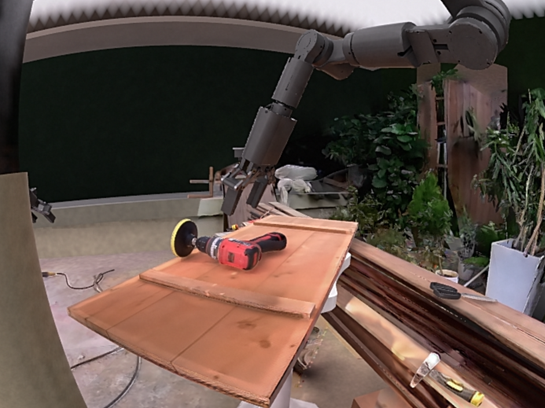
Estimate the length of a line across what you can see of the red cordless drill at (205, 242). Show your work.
Real size ≈ 23.0 cm
Endpoints: (171, 238), (269, 252)
Apparent size = √((269 − 171)² + (252 − 238)²) = 99 px
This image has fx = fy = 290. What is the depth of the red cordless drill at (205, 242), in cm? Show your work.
Distance = focal length × real size / apparent size = 290 × 23.0 / 99 = 67.4 cm
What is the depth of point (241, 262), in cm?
58.1
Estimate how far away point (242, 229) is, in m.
0.962
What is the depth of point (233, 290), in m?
0.485
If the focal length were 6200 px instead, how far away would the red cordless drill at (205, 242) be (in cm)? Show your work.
Distance = focal length × real size / apparent size = 6200 × 23.0 / 99 = 1440.4 cm
